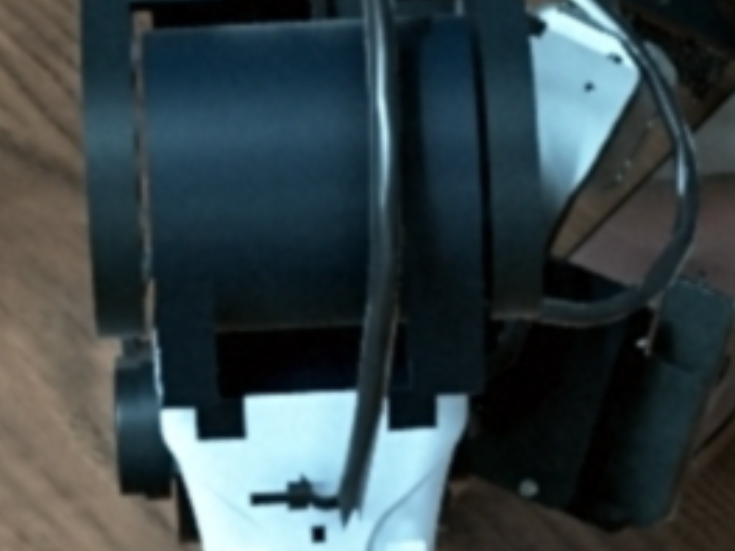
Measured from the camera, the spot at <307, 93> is 1131 millimetres away.
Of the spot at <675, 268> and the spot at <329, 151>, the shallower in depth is the spot at <329, 151>.
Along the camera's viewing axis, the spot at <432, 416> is 1164 millimetres out.
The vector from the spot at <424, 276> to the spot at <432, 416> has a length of 39 millimetres.
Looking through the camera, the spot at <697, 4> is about 1641 millimetres away.
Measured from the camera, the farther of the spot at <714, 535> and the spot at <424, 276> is the spot at <714, 535>.
